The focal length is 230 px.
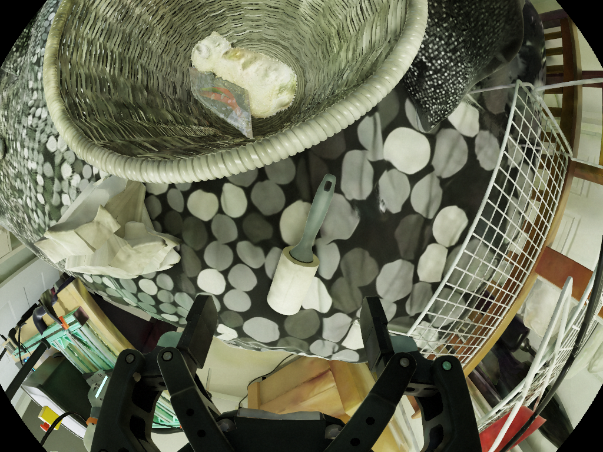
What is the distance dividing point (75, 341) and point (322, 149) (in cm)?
76.3

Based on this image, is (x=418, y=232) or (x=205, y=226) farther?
(x=418, y=232)

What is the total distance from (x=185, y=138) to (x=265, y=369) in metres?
1.824

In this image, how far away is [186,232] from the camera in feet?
1.203

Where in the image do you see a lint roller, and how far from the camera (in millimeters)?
[305, 262], 353 millimeters

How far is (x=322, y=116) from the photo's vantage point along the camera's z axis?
0.319ft

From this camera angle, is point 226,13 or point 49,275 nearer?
point 226,13

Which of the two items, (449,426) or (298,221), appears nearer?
(449,426)

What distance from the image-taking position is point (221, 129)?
0.340 metres

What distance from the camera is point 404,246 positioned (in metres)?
0.437

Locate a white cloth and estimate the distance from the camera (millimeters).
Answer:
(103, 216), 192 millimeters

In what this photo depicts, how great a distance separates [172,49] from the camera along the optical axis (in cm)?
21.8

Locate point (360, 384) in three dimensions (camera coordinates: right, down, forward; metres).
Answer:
(0.327, 0.882, 1.074)

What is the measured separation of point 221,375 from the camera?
5.061ft

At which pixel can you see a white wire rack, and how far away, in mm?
(433, 298), 299 mm

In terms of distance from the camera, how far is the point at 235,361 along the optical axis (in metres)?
1.502

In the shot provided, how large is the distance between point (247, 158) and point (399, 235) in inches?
15.68

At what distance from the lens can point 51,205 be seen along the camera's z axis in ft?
0.953

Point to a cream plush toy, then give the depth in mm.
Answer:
[234, 67], 249 mm

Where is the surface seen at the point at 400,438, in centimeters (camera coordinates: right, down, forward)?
(65.1, 139.6, 98.6)

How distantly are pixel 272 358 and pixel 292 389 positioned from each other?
32.2 cm
